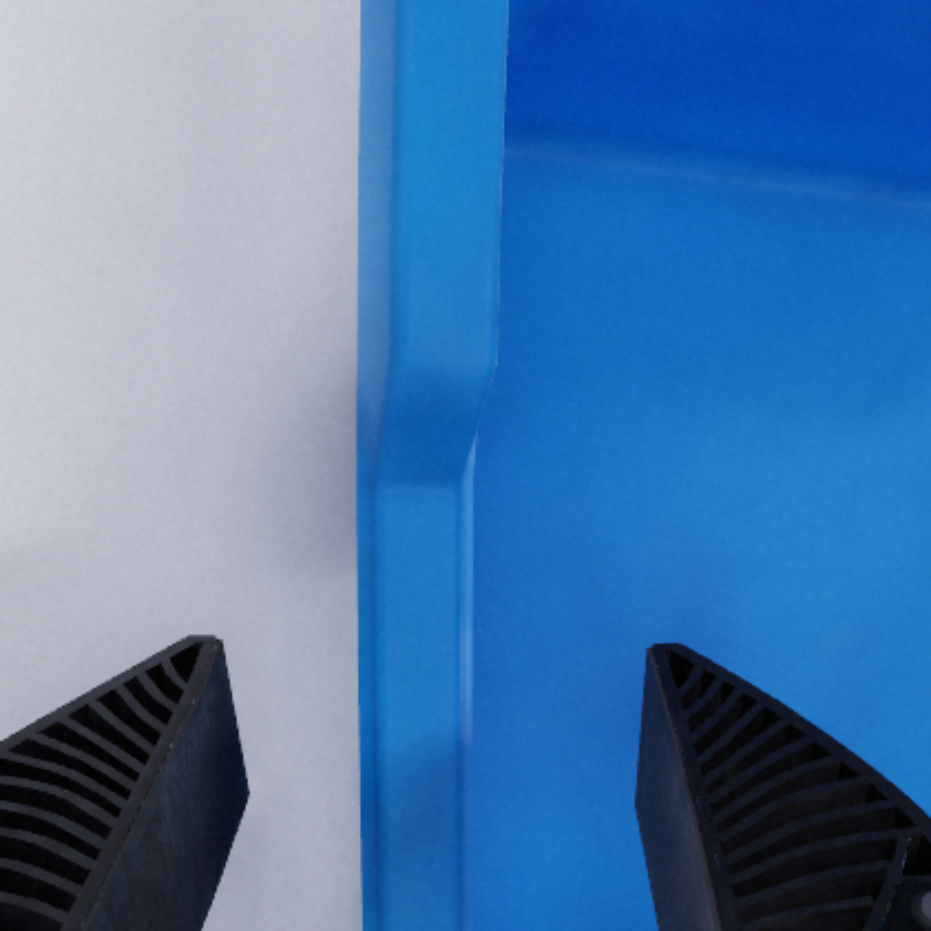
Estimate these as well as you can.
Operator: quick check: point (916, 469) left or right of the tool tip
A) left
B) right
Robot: B
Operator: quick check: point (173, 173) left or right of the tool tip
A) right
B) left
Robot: B
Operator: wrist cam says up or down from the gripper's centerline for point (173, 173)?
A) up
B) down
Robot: A
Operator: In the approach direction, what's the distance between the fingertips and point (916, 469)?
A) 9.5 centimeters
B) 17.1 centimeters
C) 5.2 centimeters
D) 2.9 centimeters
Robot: A
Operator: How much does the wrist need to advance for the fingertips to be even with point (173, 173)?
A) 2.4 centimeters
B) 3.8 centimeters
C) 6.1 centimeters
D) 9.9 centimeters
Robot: C
